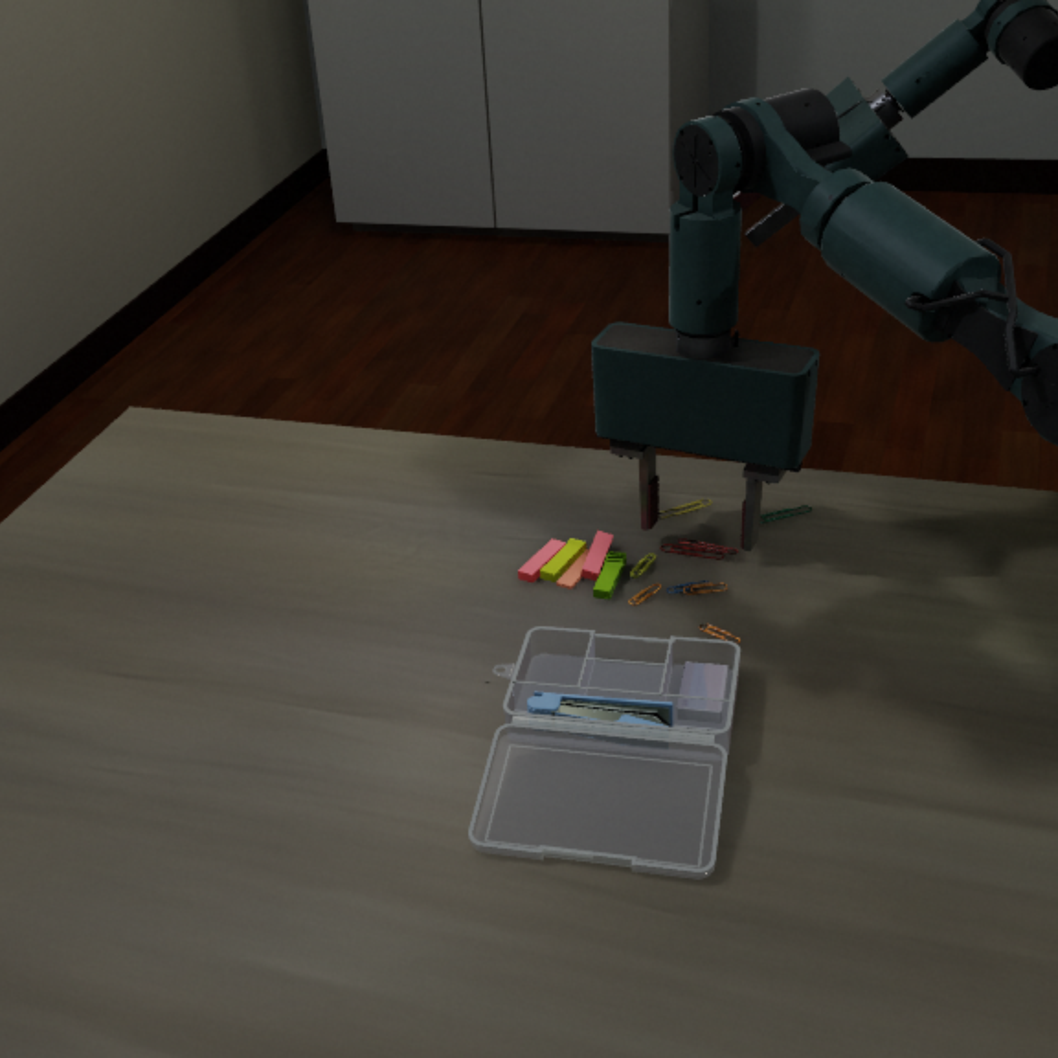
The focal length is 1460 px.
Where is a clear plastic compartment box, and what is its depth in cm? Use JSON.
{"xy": [605, 809], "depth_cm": 87.3}
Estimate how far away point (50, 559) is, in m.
1.20
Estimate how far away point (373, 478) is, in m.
1.26
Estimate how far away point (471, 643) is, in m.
1.04
